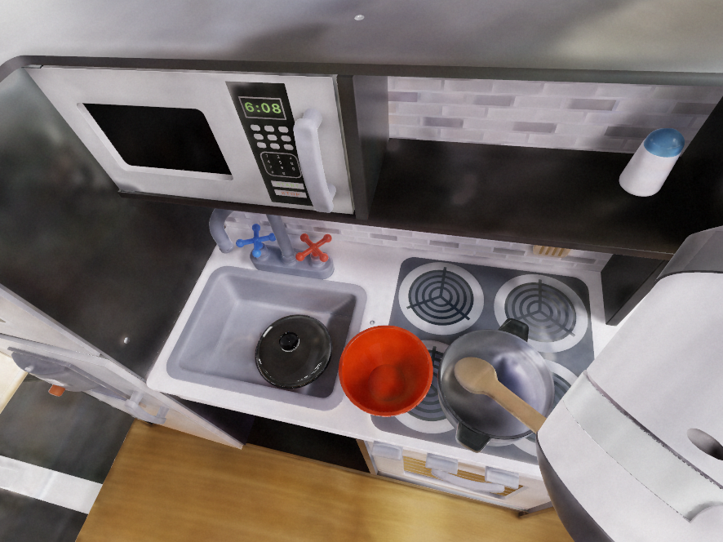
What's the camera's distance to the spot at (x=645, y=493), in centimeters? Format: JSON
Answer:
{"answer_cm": 17.8}
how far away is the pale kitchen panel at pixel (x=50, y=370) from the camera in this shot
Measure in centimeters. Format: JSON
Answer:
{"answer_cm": 55.0}
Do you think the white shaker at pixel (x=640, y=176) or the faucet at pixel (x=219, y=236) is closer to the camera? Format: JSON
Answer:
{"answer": "white shaker"}
